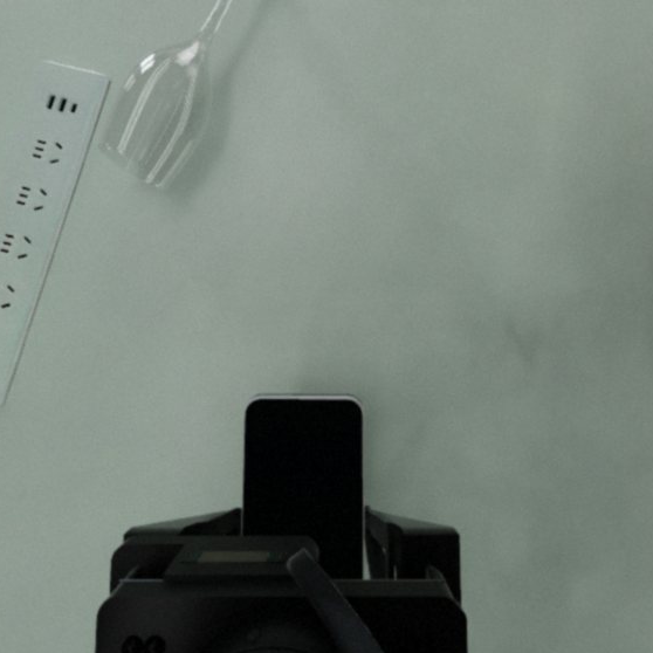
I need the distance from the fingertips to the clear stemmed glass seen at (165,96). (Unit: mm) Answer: 291
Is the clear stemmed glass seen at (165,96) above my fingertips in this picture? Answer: yes
